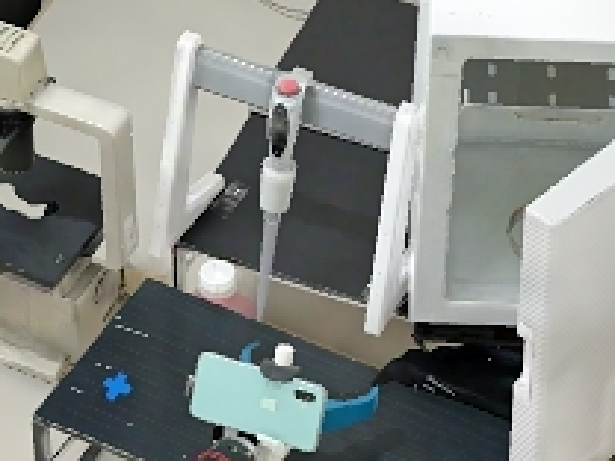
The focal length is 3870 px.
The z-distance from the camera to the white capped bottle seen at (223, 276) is fourteen feet.
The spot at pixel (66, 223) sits fifteen feet from the camera.
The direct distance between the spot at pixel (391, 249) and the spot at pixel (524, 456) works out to one foot.
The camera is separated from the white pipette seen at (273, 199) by fourteen feet.
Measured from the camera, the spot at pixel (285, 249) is fifteen feet away.
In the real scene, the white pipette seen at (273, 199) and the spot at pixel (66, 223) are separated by one foot, point to point.
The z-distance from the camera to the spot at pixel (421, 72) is fourteen feet.
